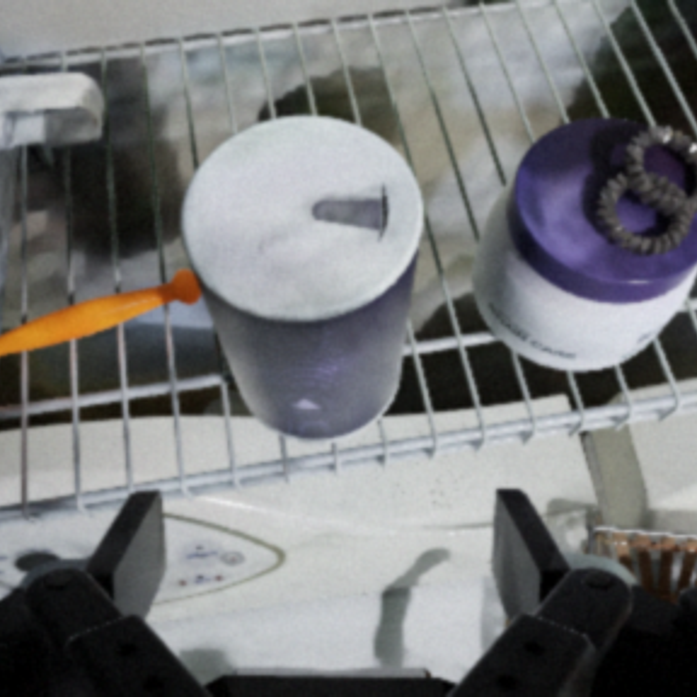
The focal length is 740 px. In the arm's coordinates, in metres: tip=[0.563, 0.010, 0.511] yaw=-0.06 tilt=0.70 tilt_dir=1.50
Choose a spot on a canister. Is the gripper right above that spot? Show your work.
Canister: pixel (267, 250)
Going straight down, the gripper lands at: (324, 635)
Error right in the picture ≈ -0.021 m
Error up in the picture ≈ 0.093 m
Picture right, in the arm's axes = (cos(yaw), sin(yaw)) = (cos(-0.06), sin(-0.06)) = (0.998, -0.060)
Picture up, in the arm's axes = (-sin(yaw), cos(yaw)) = (0.060, 0.998)
Move = error right × picture right + error up × picture up = -0.021 × (0.998, -0.060) + 0.093 × (0.060, 0.998) = (-0.015, 0.094) m
Target = tip + move = (0.563, 0.010) + (-0.015, 0.094) = (0.548, 0.104) m
Distance to move = √((-0.015)² + 0.094²) = 0.095 m
Lined up (within 0.02 m)? 0.095 ≥ 0.02, so no
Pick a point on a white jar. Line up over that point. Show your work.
White jar: pixel (523, 327)
Going straight down, the gripper lands at: (324, 635)
Error right in the picture ≈ 0.095 m
Error up in the picture ≈ 0.116 m
Picture right, in the arm's axes = (cos(yaw), sin(yaw)) = (cos(-0.06), sin(-0.06)) = (0.998, -0.060)
Picture up, in the arm's axes = (-sin(yaw), cos(yaw)) = (0.060, 0.998)
Move = error right × picture right + error up × picture up = 0.095 × (0.998, -0.060) + 0.116 × (0.060, 0.998) = (0.102, 0.110) m
Target = tip + move = (0.563, 0.010) + (0.102, 0.110) = (0.665, 0.120) m
Distance to move = √(0.102² + 0.110²) = 0.150 m
Lined up to begin with (within 0.02 m)? 0.150 ≥ 0.02, so no
